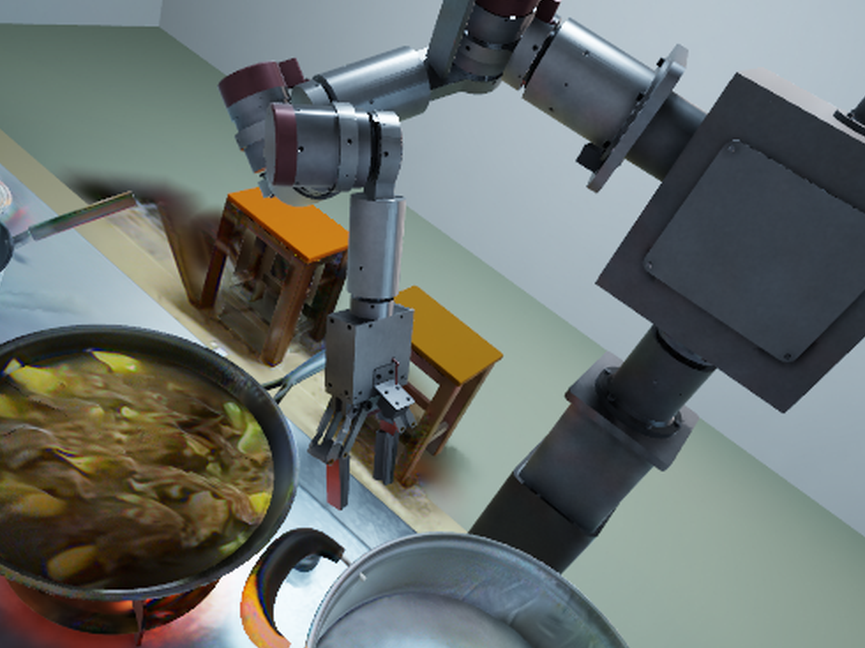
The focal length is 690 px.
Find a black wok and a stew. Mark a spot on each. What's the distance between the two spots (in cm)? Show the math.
Black wok: at (103, 339), depth ≈ 77.2 cm
Stew: at (209, 458), depth ≈ 71.3 cm
Offset across the image ≈ 18.4 cm
Depth offset = 77.2 - 71.3 = 5.9 cm
Total distance = sqrt(offset across the image^2 + depth offset^2) = sqrt(18.4^2 + 5.9^2) = 19.3 cm
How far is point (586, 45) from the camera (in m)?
0.800
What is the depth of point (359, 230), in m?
0.615
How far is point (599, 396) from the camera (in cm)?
98.1
